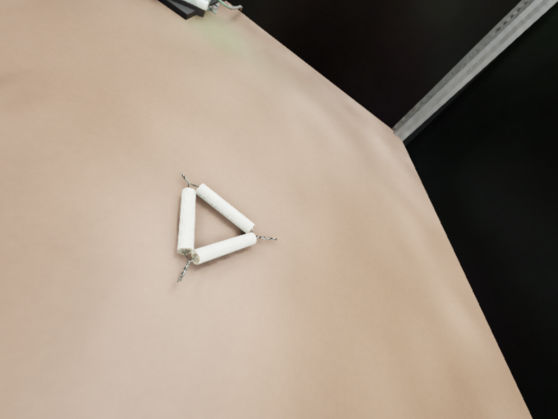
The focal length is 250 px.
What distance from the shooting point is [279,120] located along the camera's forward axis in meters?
0.379

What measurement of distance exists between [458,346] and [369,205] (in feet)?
0.675

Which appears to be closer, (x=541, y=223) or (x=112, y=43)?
(x=112, y=43)

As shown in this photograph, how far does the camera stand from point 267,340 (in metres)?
0.168

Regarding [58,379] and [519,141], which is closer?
[58,379]

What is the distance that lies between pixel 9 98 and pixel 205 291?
0.616ft

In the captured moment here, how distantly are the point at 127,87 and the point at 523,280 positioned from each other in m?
0.588

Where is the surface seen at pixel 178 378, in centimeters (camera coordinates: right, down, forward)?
(-5.4, 9.1, 13.1)

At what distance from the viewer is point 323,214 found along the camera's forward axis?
293mm

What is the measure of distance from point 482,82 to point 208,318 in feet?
2.664

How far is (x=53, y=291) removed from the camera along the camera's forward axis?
0.416 feet

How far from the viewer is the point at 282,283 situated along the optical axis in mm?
203

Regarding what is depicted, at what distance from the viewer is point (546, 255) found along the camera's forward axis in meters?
0.357

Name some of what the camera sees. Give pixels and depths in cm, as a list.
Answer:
- white clay triangle (240, 244): 19.1 cm

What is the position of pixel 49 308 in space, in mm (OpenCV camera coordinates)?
(-112, 49, 122)

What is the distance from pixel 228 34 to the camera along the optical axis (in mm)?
476

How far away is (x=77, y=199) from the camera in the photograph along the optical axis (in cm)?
16.0

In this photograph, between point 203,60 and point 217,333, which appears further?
point 203,60
